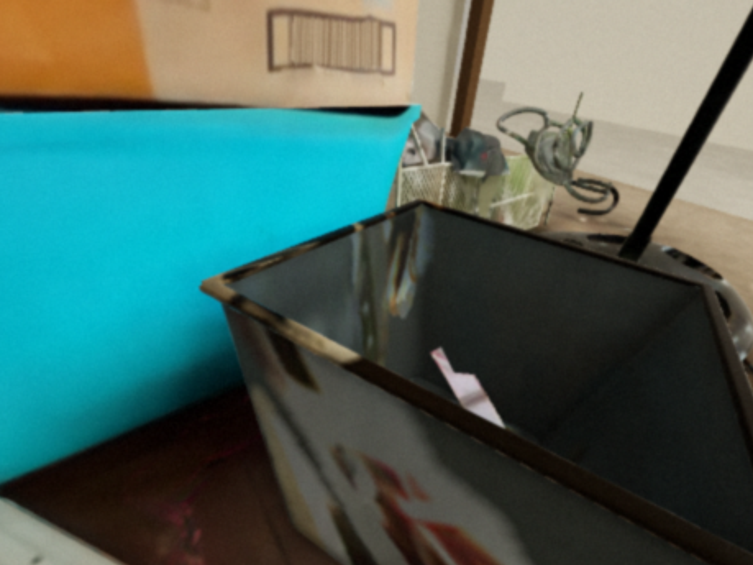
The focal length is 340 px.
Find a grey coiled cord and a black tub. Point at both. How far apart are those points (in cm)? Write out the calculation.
Grey coiled cord: at (542, 148), depth ~ 55.4 cm
Black tub: at (563, 353), depth ~ 37.7 cm
Difference in the image plane ~ 32.2 cm
Depth difference = 55.4 - 37.7 = 17.7 cm
Distance = sqrt(difference in the image plane**2 + depth difference**2) = sqrt(32.2**2 + 17.7**2) = 36.7 cm
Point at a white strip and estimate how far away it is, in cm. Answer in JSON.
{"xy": [461, 386], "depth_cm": 41.2}
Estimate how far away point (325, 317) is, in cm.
31.8
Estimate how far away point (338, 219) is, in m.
0.37
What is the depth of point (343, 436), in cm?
21.8
